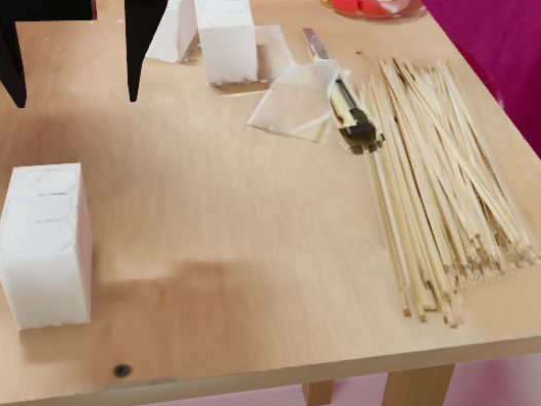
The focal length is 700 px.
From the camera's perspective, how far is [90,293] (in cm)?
40.8

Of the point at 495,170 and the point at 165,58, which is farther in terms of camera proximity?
the point at 165,58

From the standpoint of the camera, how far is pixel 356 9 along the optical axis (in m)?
0.702

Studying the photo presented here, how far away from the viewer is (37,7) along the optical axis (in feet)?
0.843

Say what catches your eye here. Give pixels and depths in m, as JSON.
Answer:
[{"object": "bamboo skewer", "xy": [499, 178], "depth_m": 0.501}, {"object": "utility knife", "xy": [354, 135], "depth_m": 0.522}]

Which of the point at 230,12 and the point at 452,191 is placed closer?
the point at 452,191

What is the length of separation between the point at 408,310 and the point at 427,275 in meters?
0.031

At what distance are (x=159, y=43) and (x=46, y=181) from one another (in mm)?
249

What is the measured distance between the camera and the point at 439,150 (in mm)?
512

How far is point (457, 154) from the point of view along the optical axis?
20.02 inches

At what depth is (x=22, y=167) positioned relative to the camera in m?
0.416

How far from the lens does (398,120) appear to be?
551mm

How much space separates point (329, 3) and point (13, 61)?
0.415m

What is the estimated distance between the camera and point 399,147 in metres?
0.520

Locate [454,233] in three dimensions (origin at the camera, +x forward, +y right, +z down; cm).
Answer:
(45.0, 12.0, 2.0)

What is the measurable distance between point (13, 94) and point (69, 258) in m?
0.091

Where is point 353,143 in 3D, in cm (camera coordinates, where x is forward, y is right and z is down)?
(52.7, 6.3, -4.5)

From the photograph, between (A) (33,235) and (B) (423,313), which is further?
(B) (423,313)
